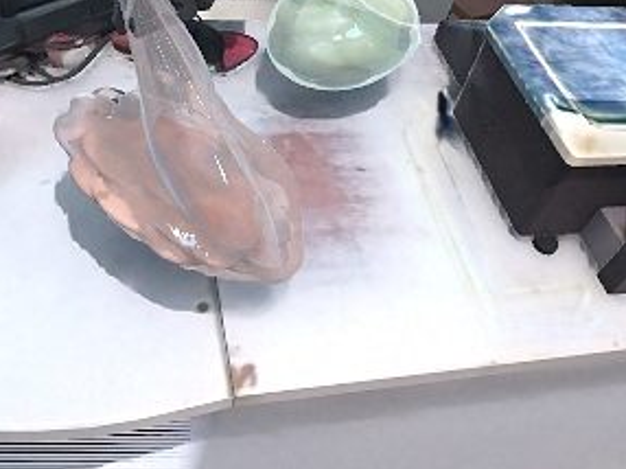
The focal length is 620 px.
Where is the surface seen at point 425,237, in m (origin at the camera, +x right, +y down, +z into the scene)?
(0.136, 0.002, 0.768)

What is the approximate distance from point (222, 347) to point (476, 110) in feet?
1.57

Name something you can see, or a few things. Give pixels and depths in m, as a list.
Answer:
- weighing scale [572,60]: 0.787 m

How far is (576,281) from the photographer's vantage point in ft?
2.52

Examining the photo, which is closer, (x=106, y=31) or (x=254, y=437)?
(x=254, y=437)

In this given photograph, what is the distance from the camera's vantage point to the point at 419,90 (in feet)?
3.13

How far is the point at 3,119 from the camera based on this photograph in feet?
2.50

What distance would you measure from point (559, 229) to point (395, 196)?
203 millimetres

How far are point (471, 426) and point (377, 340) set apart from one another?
13.06 inches

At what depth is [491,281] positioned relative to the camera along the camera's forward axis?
2.444 ft

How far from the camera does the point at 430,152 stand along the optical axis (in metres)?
0.87

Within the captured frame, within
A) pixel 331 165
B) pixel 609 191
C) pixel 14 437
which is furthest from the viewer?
pixel 331 165

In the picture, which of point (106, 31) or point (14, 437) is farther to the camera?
point (106, 31)

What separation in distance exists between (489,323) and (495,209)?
0.18m

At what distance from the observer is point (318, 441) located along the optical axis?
82.9 centimetres

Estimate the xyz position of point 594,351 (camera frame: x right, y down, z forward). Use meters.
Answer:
(0.306, 0.126, 0.711)

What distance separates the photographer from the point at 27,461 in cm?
66.9

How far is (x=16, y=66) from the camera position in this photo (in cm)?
79.1
